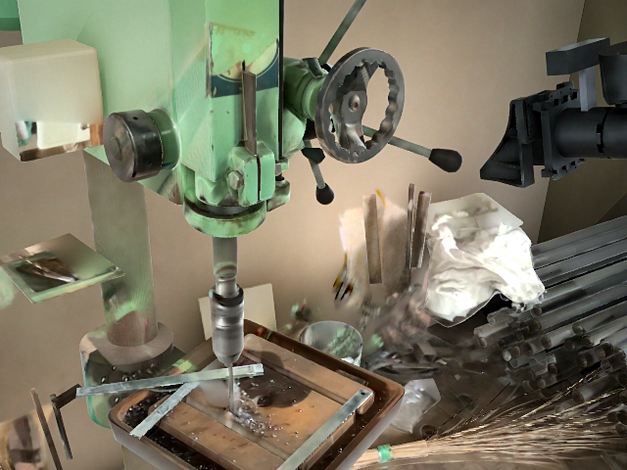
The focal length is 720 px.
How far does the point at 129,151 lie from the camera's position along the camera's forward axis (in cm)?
81.0

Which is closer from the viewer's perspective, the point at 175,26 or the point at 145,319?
the point at 175,26

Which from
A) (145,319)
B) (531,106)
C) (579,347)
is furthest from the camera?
(579,347)

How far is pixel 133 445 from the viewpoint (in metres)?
1.041

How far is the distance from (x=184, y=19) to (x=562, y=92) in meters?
0.429

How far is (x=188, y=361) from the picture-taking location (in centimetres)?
118.6

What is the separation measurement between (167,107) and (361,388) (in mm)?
541

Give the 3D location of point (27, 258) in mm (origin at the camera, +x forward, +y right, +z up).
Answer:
(1145, -455, -37)

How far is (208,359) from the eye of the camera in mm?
1211

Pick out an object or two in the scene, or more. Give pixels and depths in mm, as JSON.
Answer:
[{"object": "drill handwheel", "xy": [348, 89], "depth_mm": 832}, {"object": "straw broom", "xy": [458, 444], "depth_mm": 2042}, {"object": "long silver strip", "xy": [201, 376], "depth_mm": 1139}, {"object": "metal strip", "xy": [342, 414], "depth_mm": 1070}, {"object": "drill feed handle", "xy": [445, 163], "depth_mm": 955}, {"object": "drill press", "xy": [235, 223], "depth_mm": 854}]

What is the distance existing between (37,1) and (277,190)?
45.4 centimetres

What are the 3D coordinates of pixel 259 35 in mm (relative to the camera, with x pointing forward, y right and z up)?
(785, -59, 218)

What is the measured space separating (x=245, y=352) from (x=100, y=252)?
0.296m

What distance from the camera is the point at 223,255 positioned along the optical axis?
2.980 feet

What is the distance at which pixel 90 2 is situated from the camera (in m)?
0.904

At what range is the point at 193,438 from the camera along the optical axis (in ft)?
3.362

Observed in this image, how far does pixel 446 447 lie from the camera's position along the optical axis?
79.95 inches

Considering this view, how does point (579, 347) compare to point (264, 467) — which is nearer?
point (264, 467)
